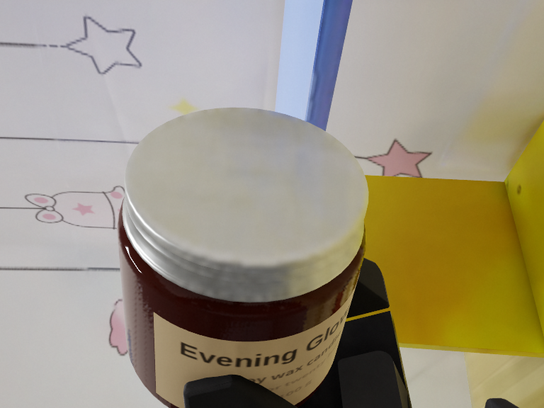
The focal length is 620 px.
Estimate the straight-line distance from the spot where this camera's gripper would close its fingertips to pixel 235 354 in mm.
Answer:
31

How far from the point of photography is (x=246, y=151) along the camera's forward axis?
152 millimetres

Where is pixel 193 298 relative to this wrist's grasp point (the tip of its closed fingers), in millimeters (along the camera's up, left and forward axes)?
(20, 10, 22)

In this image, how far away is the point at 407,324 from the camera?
615 millimetres

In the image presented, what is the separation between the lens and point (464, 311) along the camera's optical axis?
623 mm

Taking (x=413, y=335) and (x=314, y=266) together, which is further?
(x=413, y=335)

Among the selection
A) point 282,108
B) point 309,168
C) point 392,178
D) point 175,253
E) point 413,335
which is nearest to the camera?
point 175,253

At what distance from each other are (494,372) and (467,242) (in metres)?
0.200

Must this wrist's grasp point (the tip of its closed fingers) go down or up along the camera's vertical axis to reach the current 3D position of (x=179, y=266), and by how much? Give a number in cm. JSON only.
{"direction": "up", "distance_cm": 2.7}

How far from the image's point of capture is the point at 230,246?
0.127 metres

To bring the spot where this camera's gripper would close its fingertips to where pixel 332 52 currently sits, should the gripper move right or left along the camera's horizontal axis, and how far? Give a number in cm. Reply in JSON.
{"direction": "right", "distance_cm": 3.6}

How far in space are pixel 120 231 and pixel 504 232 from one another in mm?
603

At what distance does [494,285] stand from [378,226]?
0.133 metres

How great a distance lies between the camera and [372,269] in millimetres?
238

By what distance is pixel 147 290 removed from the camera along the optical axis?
0.453 feet

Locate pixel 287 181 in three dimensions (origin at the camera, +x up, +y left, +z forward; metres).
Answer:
(0.005, -0.004, 0.145)

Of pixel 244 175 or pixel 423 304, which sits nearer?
pixel 244 175

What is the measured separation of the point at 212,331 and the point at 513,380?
66.6 cm

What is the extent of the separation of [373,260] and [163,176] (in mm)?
532

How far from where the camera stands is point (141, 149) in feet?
0.486

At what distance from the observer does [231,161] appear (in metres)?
0.148

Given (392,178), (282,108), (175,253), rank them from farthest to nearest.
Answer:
(392,178) → (282,108) → (175,253)

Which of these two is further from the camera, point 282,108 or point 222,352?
point 282,108

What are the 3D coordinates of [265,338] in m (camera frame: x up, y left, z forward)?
(-0.030, 0.001, 0.138)

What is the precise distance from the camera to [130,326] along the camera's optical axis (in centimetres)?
15.9

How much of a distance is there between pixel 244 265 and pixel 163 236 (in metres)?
0.018

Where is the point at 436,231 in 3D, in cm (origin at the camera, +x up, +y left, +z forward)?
(-3.0, -17.9, 67.4)
